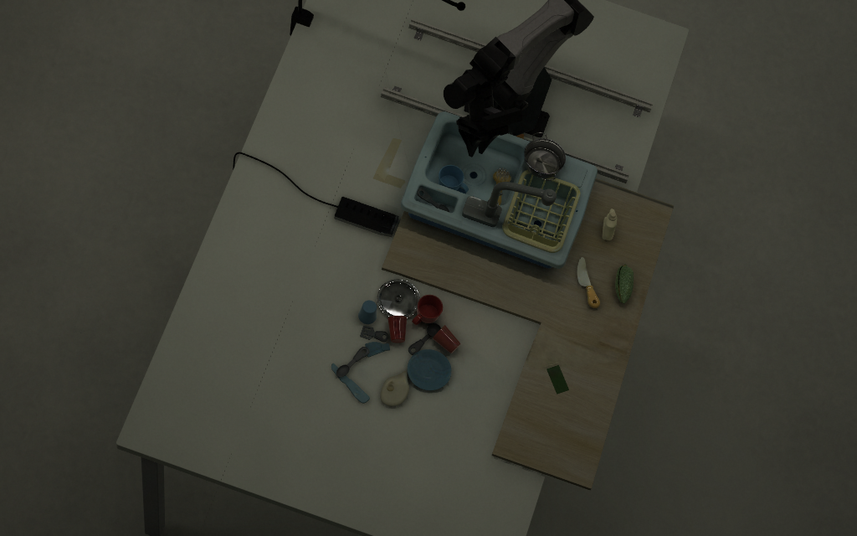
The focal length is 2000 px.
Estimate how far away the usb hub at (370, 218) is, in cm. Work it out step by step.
Real span ≈ 14.1 cm
Edges: (337, 207), (394, 227)
Apparent span = √((394 − 337)² + (227 − 207)²) = 60 px
Distance from the camera = focal length × real span ÷ apparent span = 2000 × 14.1 ÷ 60 = 470.0 cm
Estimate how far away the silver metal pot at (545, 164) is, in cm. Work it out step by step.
Real span ≈ 9.6 cm
Edges: (526, 145), (560, 169)
Apparent span = √((560 − 526)² + (169 − 145)²) = 42 px
Distance from the camera = focal length × real span ÷ apparent span = 2000 × 9.6 ÷ 42 = 457.1 cm
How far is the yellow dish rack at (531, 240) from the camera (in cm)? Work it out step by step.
Real span ≈ 14.5 cm
Edges: (511, 200), (571, 221)
Apparent span = √((571 − 511)² + (221 − 200)²) = 64 px
Distance from the camera = focal length × real span ÷ apparent span = 2000 × 14.5 ÷ 64 = 453.1 cm
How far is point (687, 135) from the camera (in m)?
5.689
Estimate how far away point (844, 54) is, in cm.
586.4
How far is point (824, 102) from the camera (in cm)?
578.7
